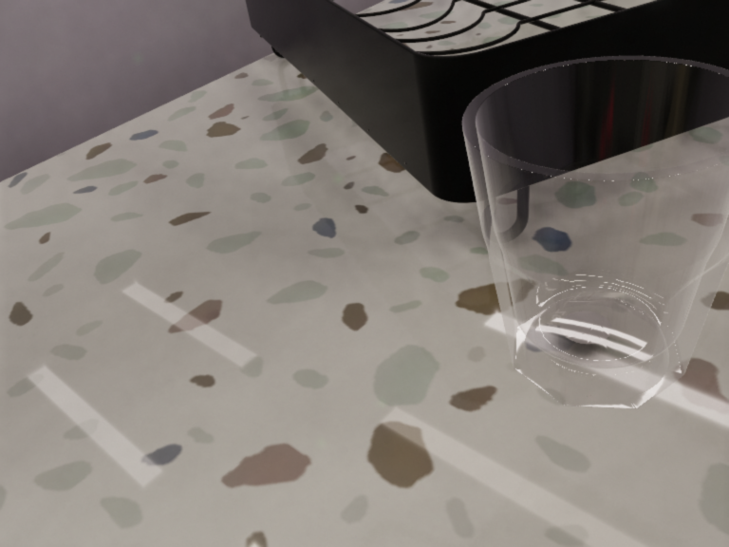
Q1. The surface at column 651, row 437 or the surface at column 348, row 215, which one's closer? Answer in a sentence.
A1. The nearer to the camera, of the surface at column 348, row 215 and the surface at column 651, row 437, is the surface at column 651, row 437.

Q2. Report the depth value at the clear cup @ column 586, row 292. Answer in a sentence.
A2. The range from the camera to the clear cup @ column 586, row 292 is 14 cm.

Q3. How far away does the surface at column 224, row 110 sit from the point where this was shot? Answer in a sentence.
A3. The camera is separated from the surface at column 224, row 110 by 39 cm.

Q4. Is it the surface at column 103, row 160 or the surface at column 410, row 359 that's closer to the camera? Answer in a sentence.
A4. In this photo, of the surface at column 103, row 160 and the surface at column 410, row 359, the one closer to the camera is the surface at column 410, row 359.

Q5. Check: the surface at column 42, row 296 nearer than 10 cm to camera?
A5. no

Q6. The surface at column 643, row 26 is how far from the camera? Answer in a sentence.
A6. The distance between the lens and the surface at column 643, row 26 is 20 cm.

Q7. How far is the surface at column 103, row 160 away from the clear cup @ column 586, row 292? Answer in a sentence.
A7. The direct distance between the surface at column 103, row 160 and the clear cup @ column 586, row 292 works out to 29 cm.

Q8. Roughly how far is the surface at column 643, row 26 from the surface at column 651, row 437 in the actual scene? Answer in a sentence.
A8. As the crow flies, the surface at column 643, row 26 to the surface at column 651, row 437 is 12 cm.

